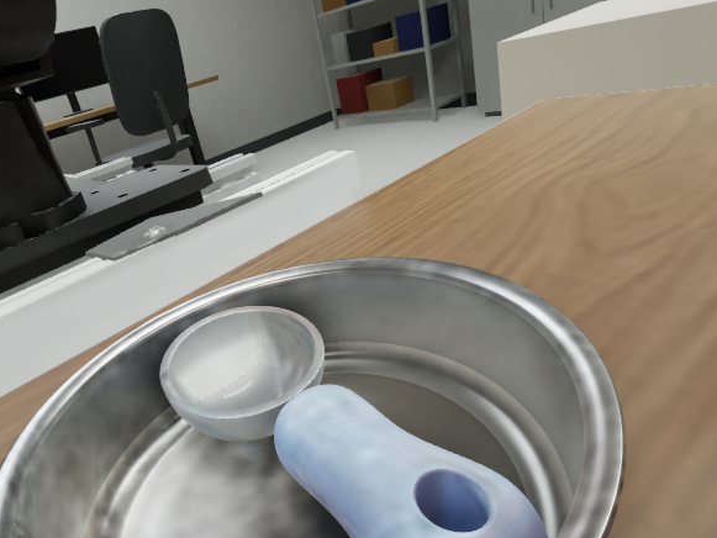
Depth estimate for the spoon at pixel [393, 497], please. In inches, please.
2.7 in

Pixel [549, 418] vs pixel [516, 164]: is the first one nearer the camera? (yes/no)
Yes

What's the depth of pixel [658, 490] in this frame in inches?
3.6 in

